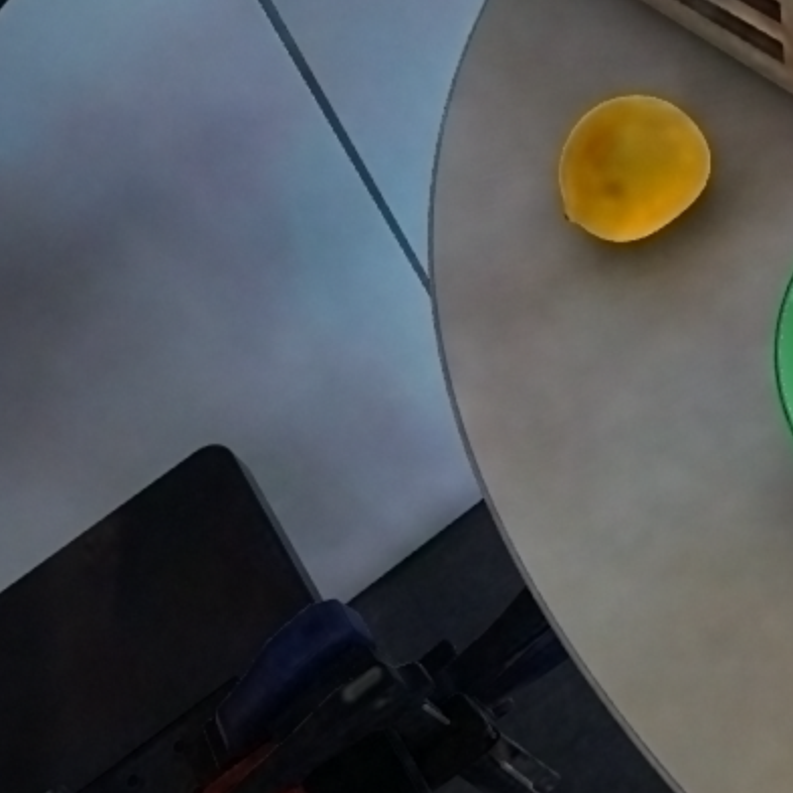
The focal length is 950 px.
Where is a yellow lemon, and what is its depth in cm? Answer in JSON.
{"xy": [618, 150], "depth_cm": 36.7}
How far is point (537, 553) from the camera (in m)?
0.352
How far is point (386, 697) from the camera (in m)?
0.378
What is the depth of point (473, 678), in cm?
46.7
